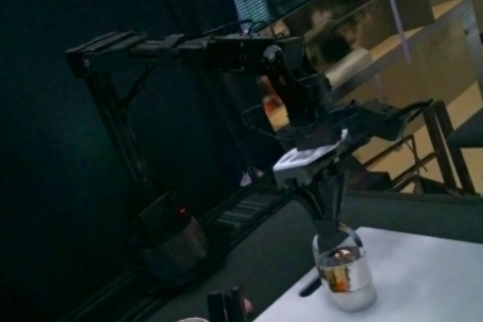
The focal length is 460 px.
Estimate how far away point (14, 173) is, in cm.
89.3
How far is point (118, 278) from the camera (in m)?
1.002
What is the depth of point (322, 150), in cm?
51.0
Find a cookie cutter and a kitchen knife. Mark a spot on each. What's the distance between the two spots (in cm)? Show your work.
Cookie cutter: at (337, 279), depth ≈ 56.1 cm
Kitchen knife: at (234, 316), depth ≈ 43.1 cm
Offset across the image ≈ 13.7 cm
Depth offset = 56.1 - 43.1 = 13.0 cm
Total distance = √(offset across the image² + depth offset²) = √(13.7² + 13.0²) = 18.9 cm
